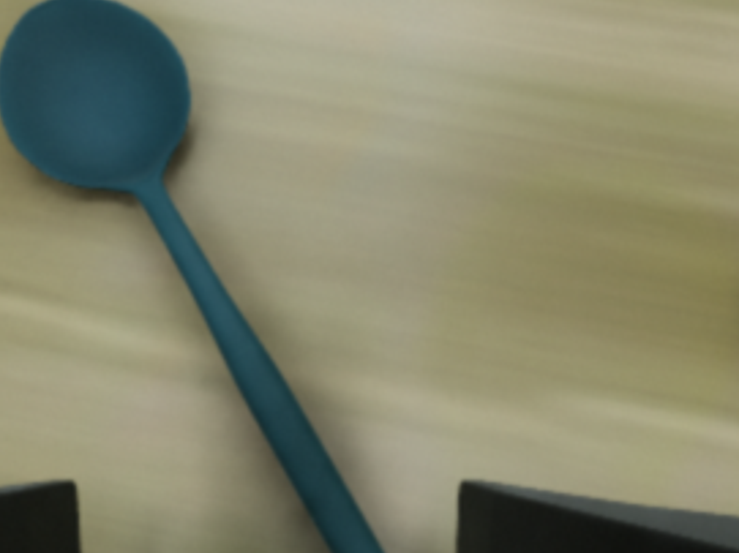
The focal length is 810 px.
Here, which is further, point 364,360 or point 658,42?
point 658,42

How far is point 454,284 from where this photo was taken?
0.168m

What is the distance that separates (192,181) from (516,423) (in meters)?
0.086

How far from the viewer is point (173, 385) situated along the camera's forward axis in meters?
0.155

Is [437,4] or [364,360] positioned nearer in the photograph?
[364,360]

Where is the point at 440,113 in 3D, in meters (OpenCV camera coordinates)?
(0.016, -0.038, 0.188)

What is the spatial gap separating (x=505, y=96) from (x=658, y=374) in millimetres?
72

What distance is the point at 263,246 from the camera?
6.68 inches

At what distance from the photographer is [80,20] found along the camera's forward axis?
17.4 cm

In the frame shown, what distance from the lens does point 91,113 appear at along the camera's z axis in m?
0.177

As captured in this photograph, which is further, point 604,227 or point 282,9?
point 282,9

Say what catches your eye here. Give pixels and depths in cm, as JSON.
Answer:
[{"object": "dark teal spoon", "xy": [88, 115], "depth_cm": 17.7}]

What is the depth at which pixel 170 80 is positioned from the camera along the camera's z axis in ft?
0.579

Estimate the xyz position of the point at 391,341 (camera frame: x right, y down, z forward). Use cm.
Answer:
(0.4, 1.3, 16.2)

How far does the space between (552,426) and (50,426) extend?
0.314 feet

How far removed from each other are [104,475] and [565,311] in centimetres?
9.6

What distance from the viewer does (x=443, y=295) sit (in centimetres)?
16.7

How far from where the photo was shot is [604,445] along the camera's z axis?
0.155 metres
